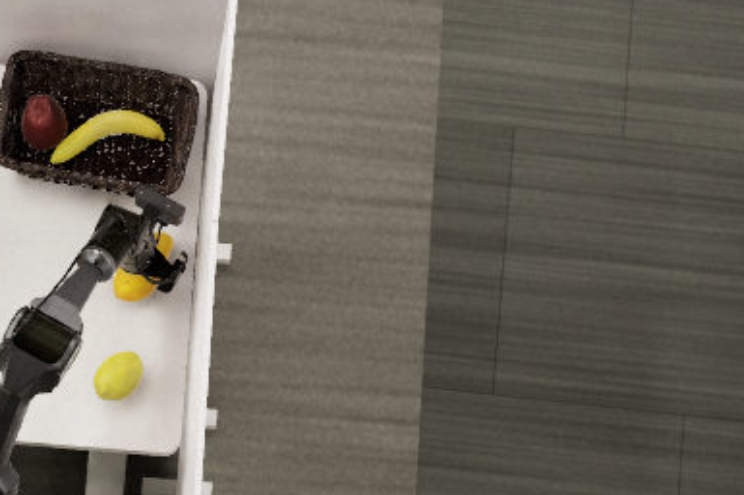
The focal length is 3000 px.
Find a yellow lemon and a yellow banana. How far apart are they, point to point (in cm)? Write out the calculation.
Yellow lemon: at (114, 372), depth ~ 443.3 cm
Yellow banana: at (138, 122), depth ~ 455.7 cm
Offset across the image ~ 37.7 cm
Depth offset = 455.7 - 443.3 = 12.4 cm
Distance = sqrt(offset across the image**2 + depth offset**2) = sqrt(37.7**2 + 12.4**2) = 39.7 cm
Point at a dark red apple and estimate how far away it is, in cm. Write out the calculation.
Location: (39, 122)
Edge pixels: (44, 95), (44, 150)
Apparent size = 150 - 95 = 55 px
Physical size ~ 8.6 cm
Distance = focal length * physical size / apparent size = 3000 * 8.6 / 55 = 469.1 cm
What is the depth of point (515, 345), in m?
5.30
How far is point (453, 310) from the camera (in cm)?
531.4
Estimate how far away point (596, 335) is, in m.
5.31
